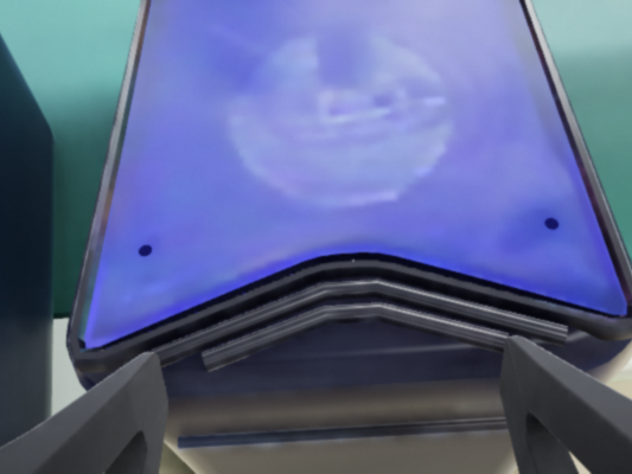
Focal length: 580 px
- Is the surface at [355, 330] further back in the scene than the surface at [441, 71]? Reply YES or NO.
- NO.
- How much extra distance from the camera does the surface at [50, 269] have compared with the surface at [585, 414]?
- 17.6 centimetres.
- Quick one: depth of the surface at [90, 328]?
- 13.1 centimetres.
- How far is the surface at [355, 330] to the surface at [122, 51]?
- 28.7 centimetres.
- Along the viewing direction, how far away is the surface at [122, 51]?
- 35.2 centimetres.
